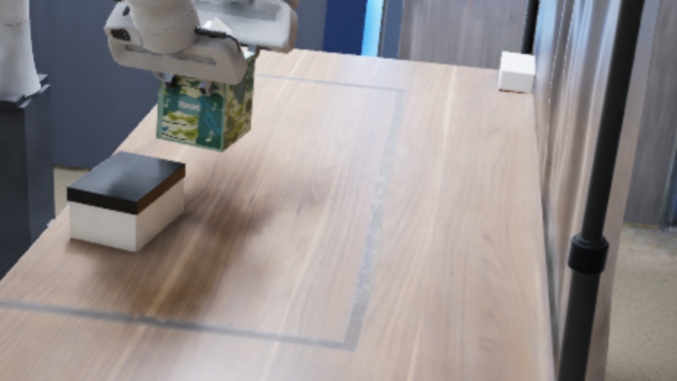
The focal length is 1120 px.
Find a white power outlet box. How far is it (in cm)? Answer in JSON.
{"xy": [514, 72], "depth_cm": 236.4}
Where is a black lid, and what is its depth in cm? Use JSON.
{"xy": [114, 180], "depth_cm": 164.4}
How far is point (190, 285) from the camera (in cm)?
153.5
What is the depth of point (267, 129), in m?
2.102
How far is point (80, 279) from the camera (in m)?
1.533
